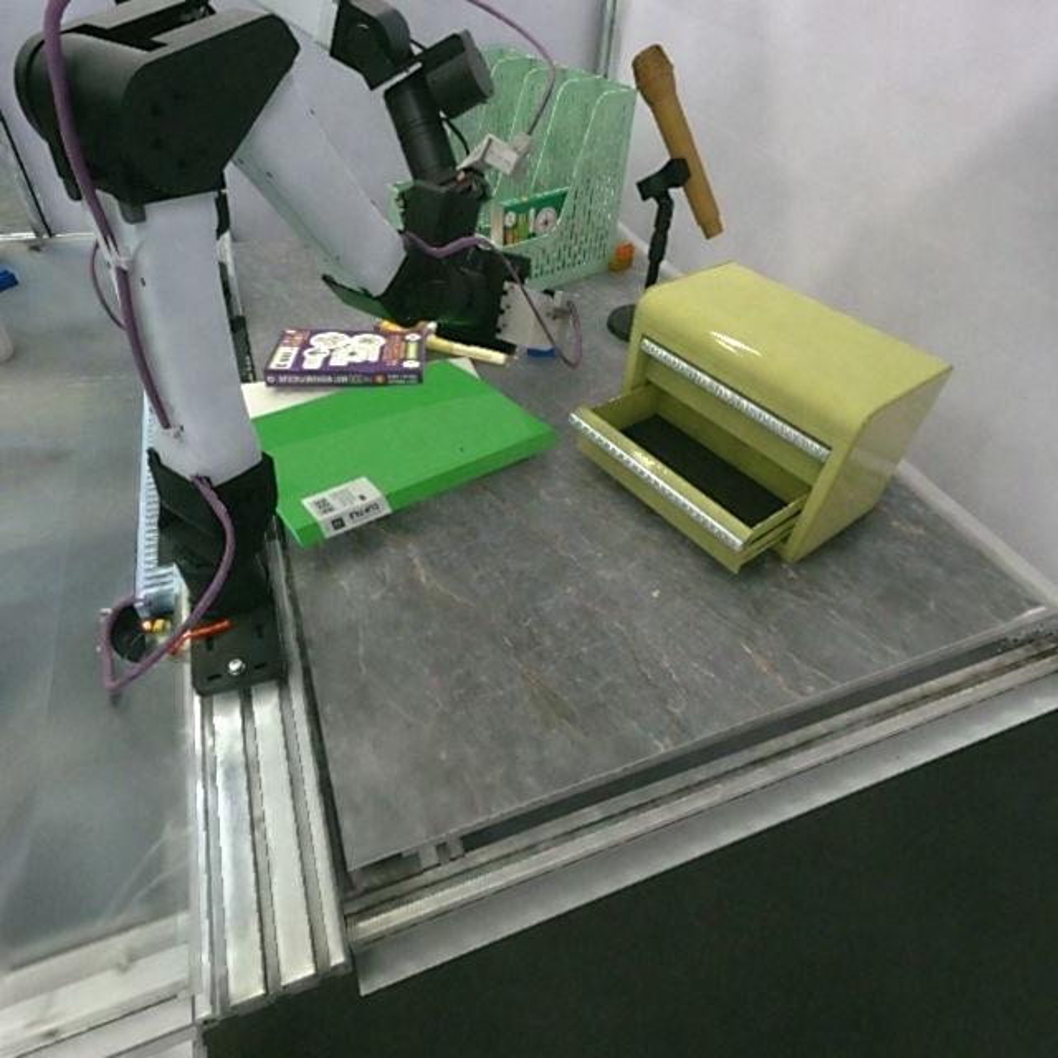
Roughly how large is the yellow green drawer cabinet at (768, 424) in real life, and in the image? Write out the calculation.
True size ≈ 31.9 cm
Edges: (630, 342), (882, 492)
Size in the image = √((882 - 630)² + (492 - 342)²) = 293 px
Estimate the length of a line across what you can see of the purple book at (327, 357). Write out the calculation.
True size ≈ 19.7 cm
Edges: (269, 357), (424, 357)
Size in the image = 424 - 269 = 155 px
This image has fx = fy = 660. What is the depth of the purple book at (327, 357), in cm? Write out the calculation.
Distance from the camera = focal length × true size / size in the image = 660 × 19.7 / 155 = 83.9 cm
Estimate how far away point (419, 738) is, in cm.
52.6
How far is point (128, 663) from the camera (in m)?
0.554
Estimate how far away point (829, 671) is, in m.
0.595
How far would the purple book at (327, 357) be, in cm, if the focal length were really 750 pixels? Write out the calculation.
Distance from the camera = focal length × true size / size in the image = 750 × 19.7 / 155 = 95.3 cm
